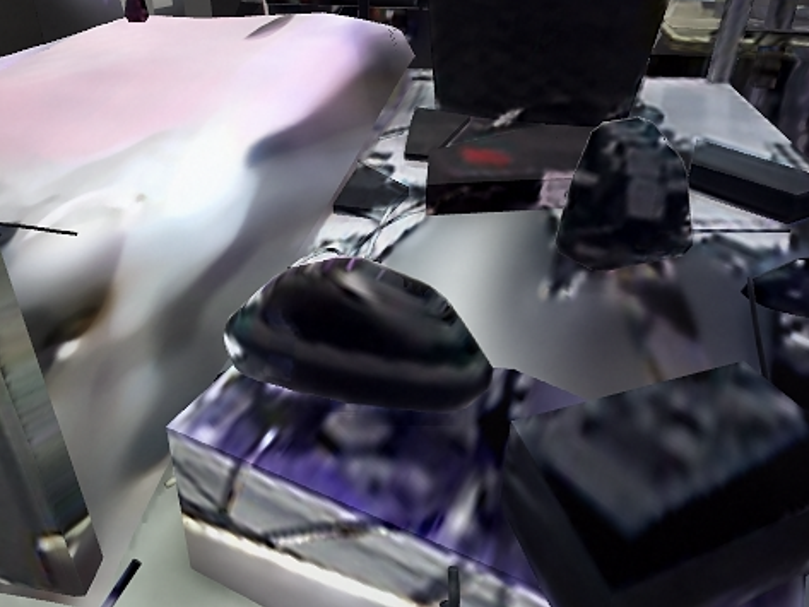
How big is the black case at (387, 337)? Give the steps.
Physical size ≈ 12.3 cm
Edges: (241, 305), (488, 360)
Size in the image = √((488 − 241)² + (360 − 305)²) = 253 px
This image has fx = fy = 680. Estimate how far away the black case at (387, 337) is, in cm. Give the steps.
Depth = focal length × physical size / size in the image = 680 × 12.3 / 253 = 33.1 cm
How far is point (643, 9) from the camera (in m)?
1.010
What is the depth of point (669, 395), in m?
0.301
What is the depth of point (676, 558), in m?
0.223
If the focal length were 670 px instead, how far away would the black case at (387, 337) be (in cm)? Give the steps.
Depth = focal length × physical size / size in the image = 670 × 12.3 / 253 = 32.6 cm
